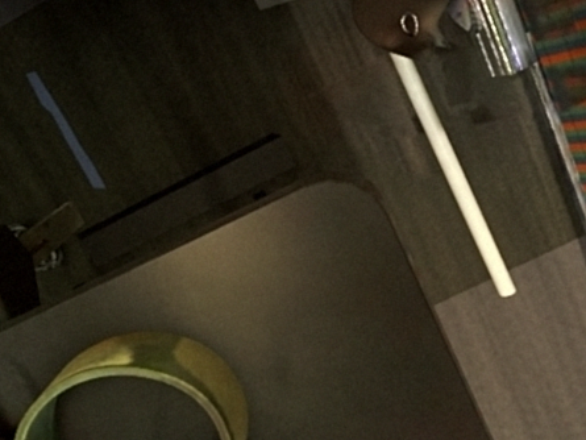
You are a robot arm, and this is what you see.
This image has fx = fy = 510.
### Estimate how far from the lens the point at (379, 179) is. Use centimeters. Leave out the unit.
107.0

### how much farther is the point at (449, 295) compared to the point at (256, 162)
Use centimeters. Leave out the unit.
22.2

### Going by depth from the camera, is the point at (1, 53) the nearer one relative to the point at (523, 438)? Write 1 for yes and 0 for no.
1

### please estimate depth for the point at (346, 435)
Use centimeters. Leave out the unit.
21.7

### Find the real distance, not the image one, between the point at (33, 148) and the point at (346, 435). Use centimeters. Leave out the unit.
95.1

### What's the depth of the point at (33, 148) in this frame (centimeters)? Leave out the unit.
95.8

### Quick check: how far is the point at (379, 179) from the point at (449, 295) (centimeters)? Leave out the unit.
30.2

